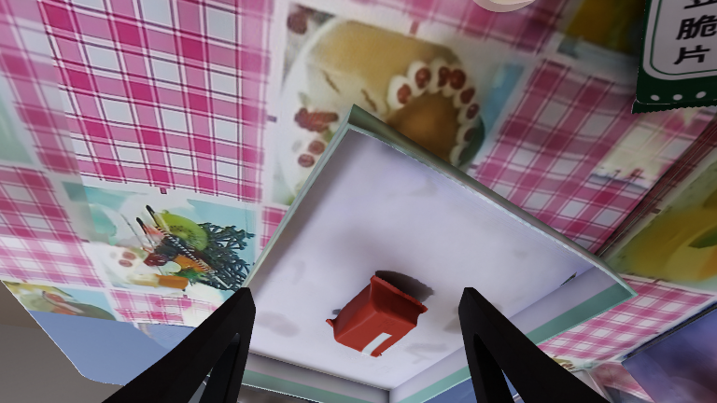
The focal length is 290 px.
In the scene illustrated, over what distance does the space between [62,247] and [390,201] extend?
24.8 centimetres

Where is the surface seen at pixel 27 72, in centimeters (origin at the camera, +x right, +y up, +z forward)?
(-16.1, 6.3, 14.1)

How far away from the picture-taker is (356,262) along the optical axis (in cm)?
22.7

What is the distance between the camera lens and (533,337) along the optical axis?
0.247 metres

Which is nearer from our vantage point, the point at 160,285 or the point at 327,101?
the point at 327,101

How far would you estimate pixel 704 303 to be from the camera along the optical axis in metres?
0.255

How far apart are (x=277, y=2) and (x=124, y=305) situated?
0.292m

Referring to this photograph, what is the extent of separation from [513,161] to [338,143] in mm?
111

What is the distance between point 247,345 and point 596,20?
200mm

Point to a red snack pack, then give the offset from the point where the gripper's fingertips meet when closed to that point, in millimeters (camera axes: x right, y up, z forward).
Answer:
(374, 316), offset (13, -51, 112)

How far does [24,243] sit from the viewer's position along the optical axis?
8.42 inches

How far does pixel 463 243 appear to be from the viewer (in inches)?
8.35

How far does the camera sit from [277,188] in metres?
0.190

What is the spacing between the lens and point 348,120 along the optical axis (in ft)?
0.425

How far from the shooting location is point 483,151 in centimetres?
17.1

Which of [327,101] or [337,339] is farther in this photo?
[337,339]

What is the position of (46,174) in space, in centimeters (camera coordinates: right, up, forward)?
(-19.0, 1.6, 17.7)
